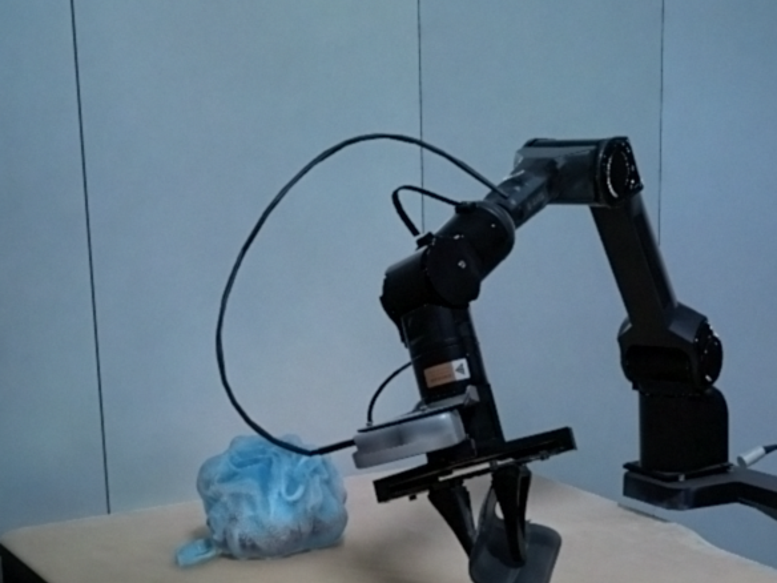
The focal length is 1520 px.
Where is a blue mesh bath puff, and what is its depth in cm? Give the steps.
Location: (268, 481)
Endpoints: (201, 501), (347, 488)
Apparent span = √((347 − 201)² + (501 − 488)²) = 147 px
Actual span ≈ 14.5 cm
Distance from the camera = focal length × actual span ÷ apparent span = 1520 × 14.5 ÷ 147 = 149.9 cm
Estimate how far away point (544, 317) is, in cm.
197.1
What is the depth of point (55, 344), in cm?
158.5
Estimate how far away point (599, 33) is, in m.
1.946
